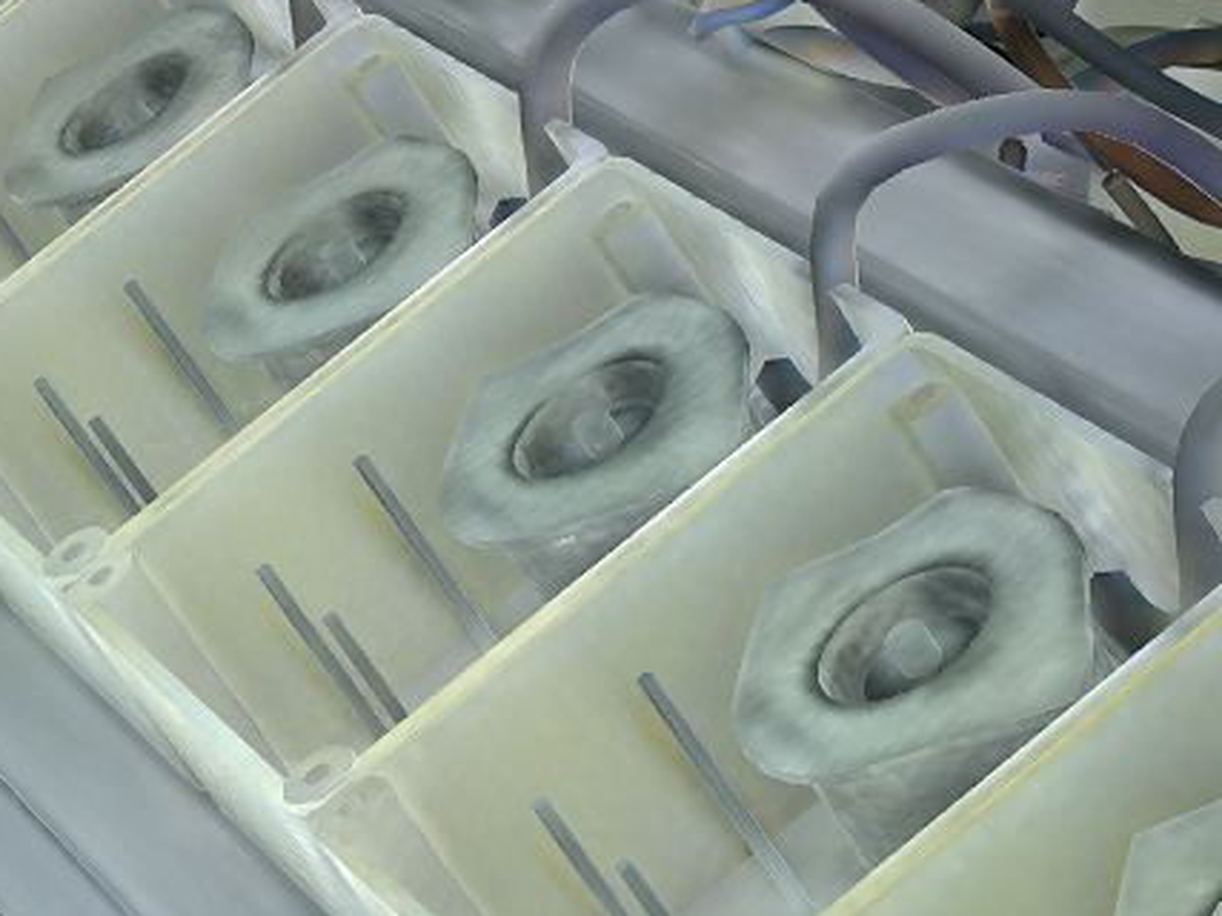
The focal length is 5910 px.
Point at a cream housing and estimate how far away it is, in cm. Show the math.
Position in the image: (528, 393)
Edges: (200, 779), (718, 209)
Size in the image = sqrt((718 - 200)^2 + (779 - 209)^2) = 770 px
Real size ≈ 5.5 cm
Distance = focal length * real size / size in the image = 5910 * 5.5 / 770 = 42.2 cm
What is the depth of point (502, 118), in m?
0.454
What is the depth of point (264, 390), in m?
0.483
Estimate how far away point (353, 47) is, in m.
0.477
